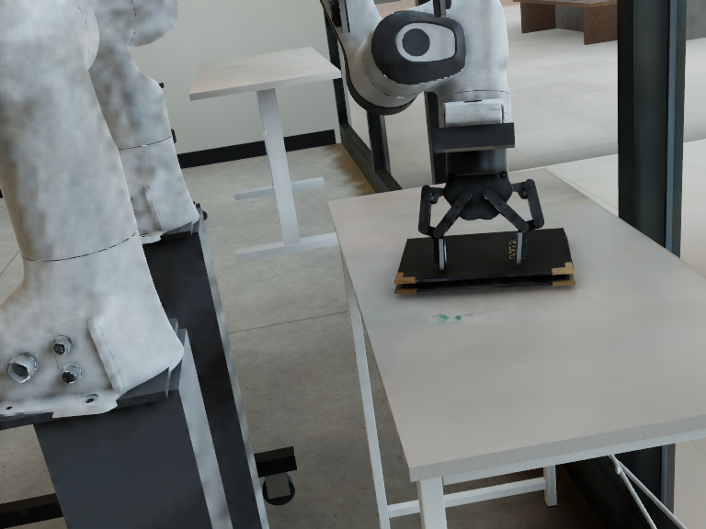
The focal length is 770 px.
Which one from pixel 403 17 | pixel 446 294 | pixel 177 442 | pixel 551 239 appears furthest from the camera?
pixel 551 239

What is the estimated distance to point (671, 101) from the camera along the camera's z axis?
114.1 centimetres

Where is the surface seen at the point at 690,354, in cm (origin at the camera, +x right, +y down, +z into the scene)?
(32.5, 8.6, 74.1)

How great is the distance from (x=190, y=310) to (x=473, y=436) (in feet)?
2.287

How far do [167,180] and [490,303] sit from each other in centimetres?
56.7

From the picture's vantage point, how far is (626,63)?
3.735 feet

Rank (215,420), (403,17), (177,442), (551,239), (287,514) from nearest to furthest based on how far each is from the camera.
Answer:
(177,442) < (403,17) < (551,239) < (215,420) < (287,514)

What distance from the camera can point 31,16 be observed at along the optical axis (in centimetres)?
57.2

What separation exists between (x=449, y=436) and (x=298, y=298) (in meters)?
2.213

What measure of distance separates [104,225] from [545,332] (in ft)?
1.508

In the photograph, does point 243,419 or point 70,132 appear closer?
point 70,132

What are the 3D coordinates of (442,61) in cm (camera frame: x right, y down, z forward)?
(10.3, -23.3, 88.3)

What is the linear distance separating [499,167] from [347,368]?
147.9 centimetres

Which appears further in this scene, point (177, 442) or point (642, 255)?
point (642, 255)

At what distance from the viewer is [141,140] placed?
3.814 ft

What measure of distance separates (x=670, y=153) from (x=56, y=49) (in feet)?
3.005

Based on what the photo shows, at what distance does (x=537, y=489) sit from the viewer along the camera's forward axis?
1.618 meters

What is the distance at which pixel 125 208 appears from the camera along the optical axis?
729 mm

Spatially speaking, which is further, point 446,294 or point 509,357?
point 446,294

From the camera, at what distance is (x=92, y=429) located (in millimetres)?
744

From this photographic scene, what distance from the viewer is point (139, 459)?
763 mm

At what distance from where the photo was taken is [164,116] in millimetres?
1189

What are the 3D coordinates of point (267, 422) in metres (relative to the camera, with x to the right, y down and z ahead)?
(-0.231, 0.432, 2.096)
